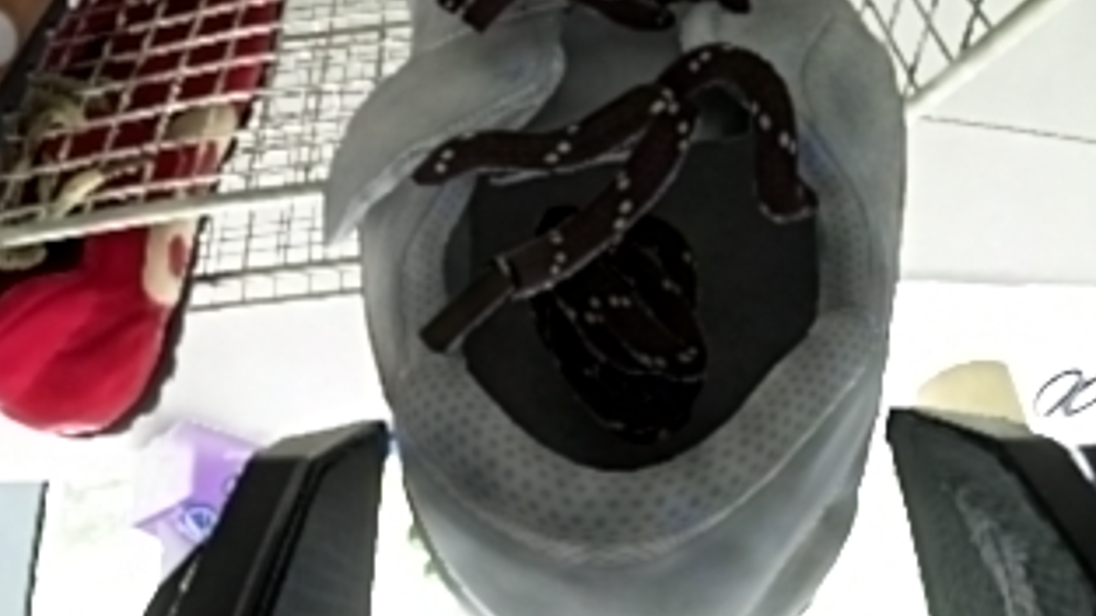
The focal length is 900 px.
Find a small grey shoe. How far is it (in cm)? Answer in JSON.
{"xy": [597, 302], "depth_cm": 9.8}
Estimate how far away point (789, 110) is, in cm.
7.8
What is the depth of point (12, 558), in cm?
102.0
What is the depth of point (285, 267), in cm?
24.6
